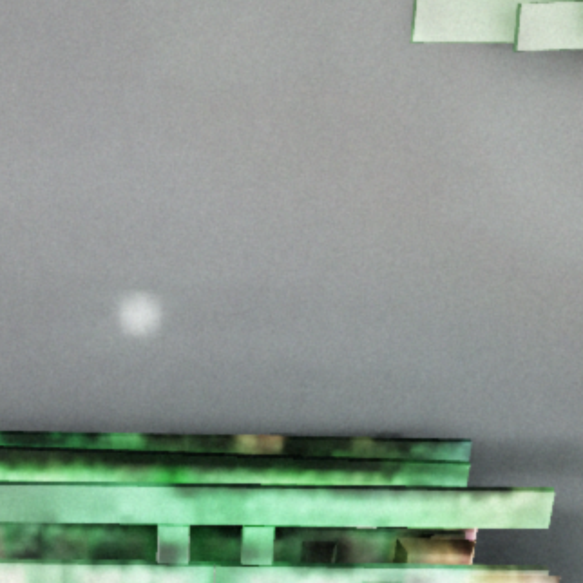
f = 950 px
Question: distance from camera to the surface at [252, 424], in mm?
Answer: 102

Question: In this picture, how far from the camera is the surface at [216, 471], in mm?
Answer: 98

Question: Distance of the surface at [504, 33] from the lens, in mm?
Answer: 95

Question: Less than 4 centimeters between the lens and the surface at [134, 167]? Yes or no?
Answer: No

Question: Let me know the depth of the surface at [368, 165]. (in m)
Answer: 0.10

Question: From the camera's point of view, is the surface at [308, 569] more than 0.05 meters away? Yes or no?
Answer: Yes

